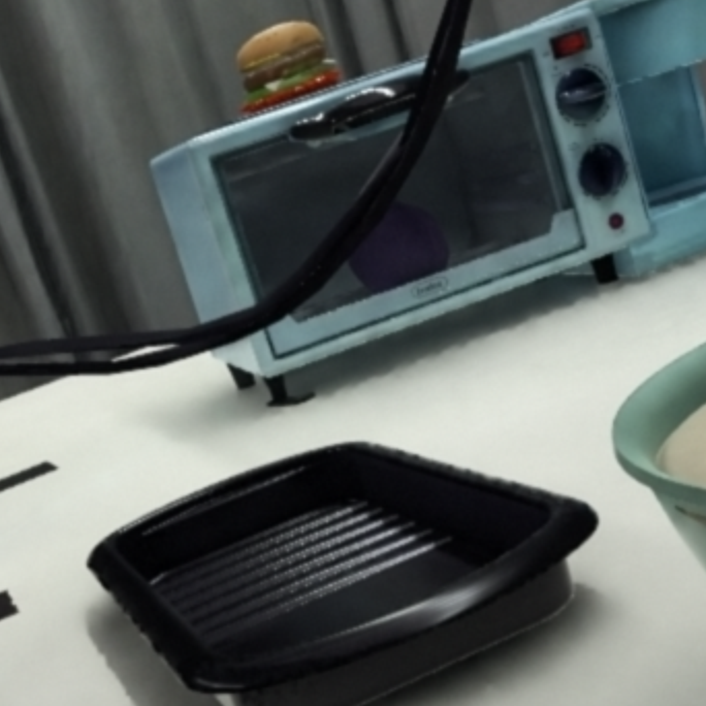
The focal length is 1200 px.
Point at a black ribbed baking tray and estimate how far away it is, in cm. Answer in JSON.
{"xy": [347, 533], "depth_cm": 54.6}
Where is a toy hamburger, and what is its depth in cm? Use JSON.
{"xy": [267, 89], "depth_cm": 89.8}
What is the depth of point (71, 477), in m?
0.885
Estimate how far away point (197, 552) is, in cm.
58.4
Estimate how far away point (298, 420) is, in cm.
82.2
